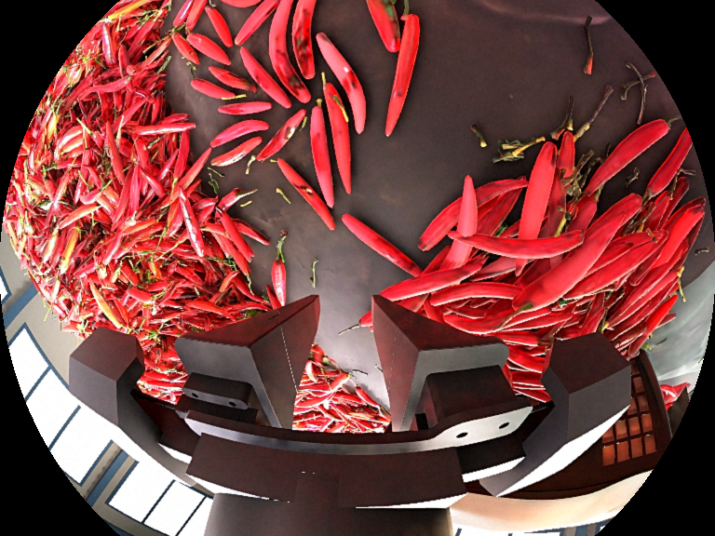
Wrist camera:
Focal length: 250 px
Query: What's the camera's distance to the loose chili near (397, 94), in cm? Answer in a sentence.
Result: From the lens, the loose chili near (397, 94) is about 17 cm away.
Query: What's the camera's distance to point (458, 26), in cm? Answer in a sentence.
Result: From the lens, point (458, 26) is about 12 cm away.
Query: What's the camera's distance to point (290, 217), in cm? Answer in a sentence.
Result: From the lens, point (290, 217) is about 32 cm away.
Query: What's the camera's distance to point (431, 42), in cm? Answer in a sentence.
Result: From the lens, point (431, 42) is about 14 cm away.
